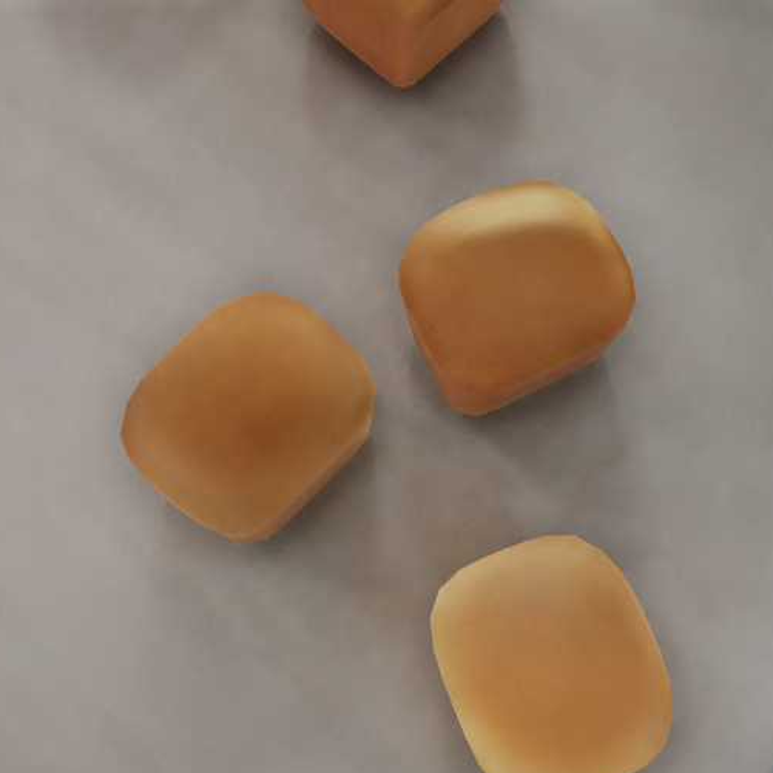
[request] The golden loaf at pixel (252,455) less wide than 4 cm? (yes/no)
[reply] No
